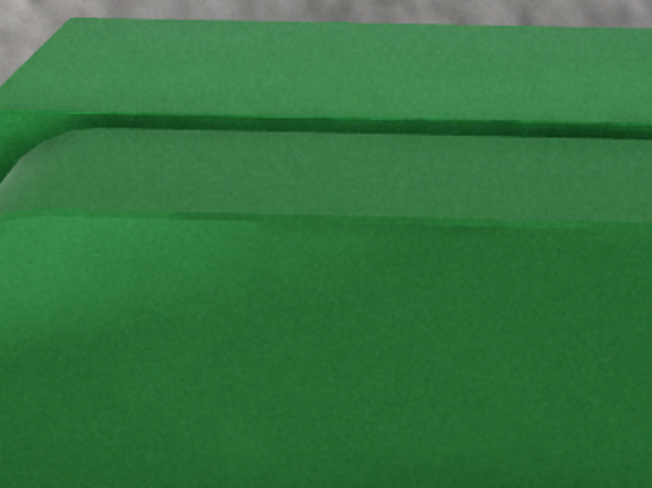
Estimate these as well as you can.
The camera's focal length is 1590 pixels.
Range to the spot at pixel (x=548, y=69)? About 13.8 cm
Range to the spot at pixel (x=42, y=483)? About 11.0 cm
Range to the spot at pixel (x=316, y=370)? About 10.7 cm
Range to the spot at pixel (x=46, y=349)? About 10.7 cm
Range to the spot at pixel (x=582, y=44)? About 14.8 cm
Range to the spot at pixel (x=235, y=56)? About 14.2 cm
